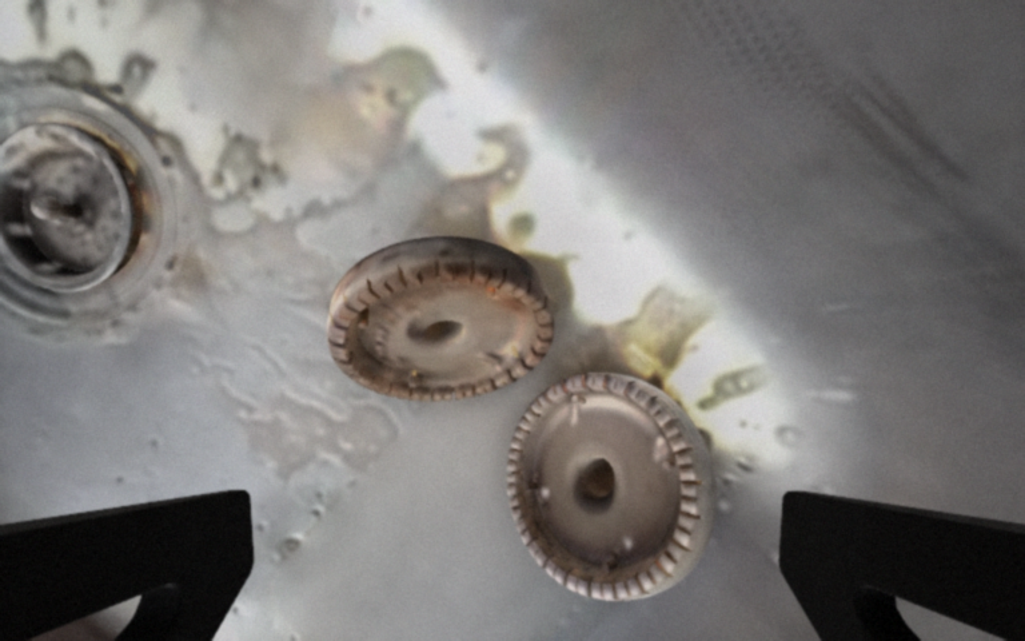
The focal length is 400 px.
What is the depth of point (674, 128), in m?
0.112
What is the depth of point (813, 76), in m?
0.075
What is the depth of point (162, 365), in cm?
16.5
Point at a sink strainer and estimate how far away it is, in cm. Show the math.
Position in the image: (66, 182)
Opposite edges: (66, 125), (66, 292)
Span in the image = 292 − 125 = 167 px
Actual span ≈ 6.3 cm
Distance from the camera = focal length × actual span / span in the image = 400 × 6.3 / 167 = 15.1 cm
